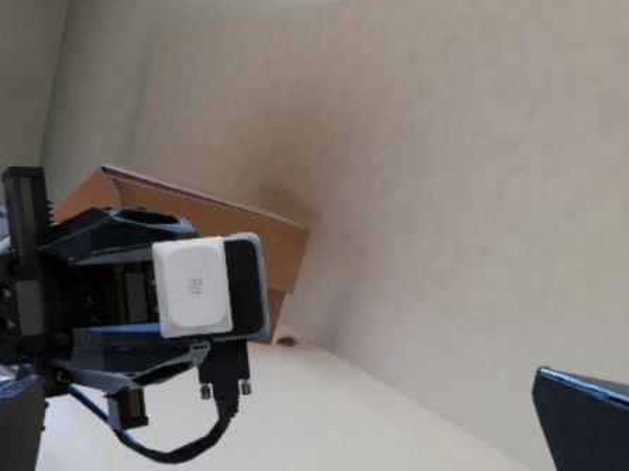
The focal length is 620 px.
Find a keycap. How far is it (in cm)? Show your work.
Location: (198, 296)
Edge pixels: (187, 239), (197, 334)
Size in pixels = √((197 − 187)² + (334 − 239)²) = 96 px
Actual size ≈ 2.3 cm
Distance = focal length × actual size ÷ size in pixels = 620 × 2.3 ÷ 96 = 14.9 cm
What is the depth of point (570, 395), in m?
0.092
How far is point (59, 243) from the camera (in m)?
0.189
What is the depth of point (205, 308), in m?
0.147
